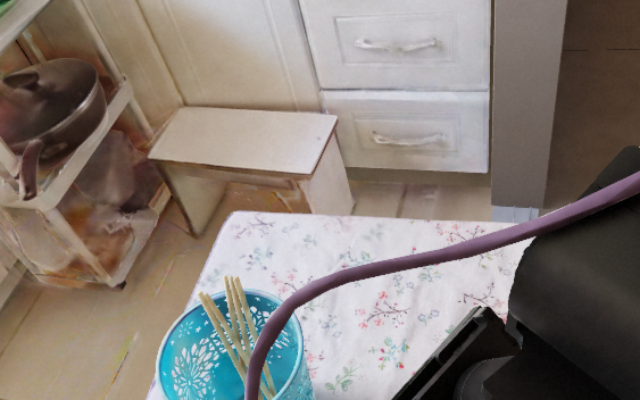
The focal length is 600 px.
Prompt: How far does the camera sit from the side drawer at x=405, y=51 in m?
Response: approximately 1.08 metres

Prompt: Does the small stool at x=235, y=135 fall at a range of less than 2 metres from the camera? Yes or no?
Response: yes

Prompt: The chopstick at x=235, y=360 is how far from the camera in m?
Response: approximately 0.56 metres

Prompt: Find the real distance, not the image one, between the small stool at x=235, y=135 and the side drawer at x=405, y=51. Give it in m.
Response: approximately 0.37 metres

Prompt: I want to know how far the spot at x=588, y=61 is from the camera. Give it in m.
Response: approximately 1.56 metres

